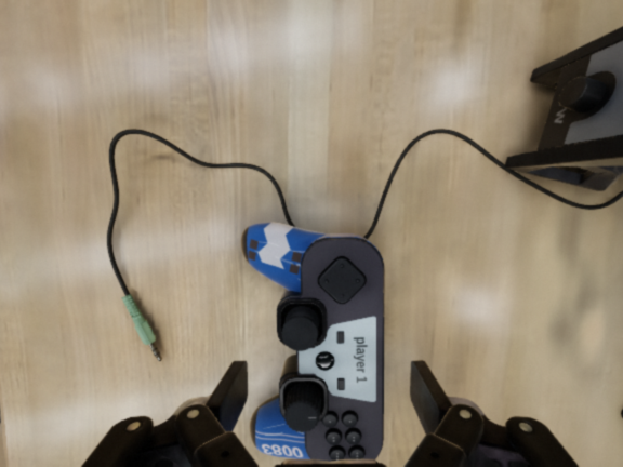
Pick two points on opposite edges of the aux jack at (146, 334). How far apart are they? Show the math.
Real span ≈ 5.1 cm
Edges: (125, 296), (161, 361)
Span in the image = √((161 - 125)² + (361 - 296)²) = 74 px
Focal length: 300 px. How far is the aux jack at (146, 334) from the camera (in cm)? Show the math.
Distance from the camera = focal length × real span / span in the image = 300 × 5.1 / 74 = 20.7 cm
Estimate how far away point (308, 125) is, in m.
0.19
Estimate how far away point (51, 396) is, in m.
0.21
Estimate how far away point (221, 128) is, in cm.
19.3
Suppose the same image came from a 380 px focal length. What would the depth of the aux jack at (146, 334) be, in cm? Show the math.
Distance from the camera = focal length × real span / span in the image = 380 × 5.1 / 74 = 26.2 cm
